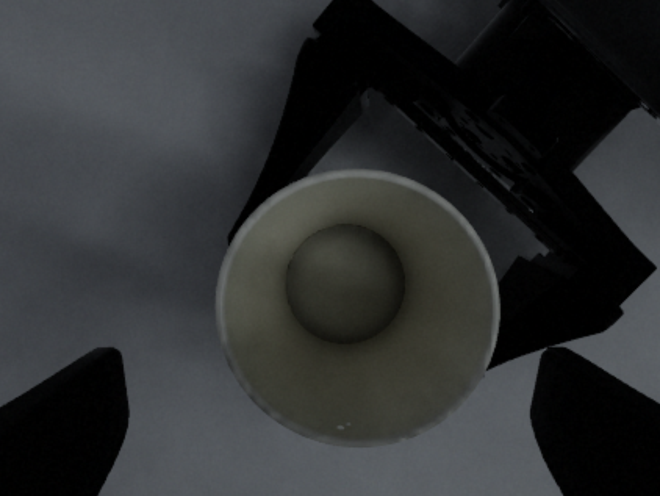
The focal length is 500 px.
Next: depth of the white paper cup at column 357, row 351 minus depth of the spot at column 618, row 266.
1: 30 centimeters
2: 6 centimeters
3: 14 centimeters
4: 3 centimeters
4
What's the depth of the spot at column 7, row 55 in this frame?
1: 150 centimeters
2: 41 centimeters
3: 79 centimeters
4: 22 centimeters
4
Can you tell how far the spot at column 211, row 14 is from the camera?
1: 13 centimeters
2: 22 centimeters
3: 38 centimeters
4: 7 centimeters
2
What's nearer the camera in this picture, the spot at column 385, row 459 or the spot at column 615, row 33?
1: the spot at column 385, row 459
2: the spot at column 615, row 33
2
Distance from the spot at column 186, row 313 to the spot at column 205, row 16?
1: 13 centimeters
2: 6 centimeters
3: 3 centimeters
1
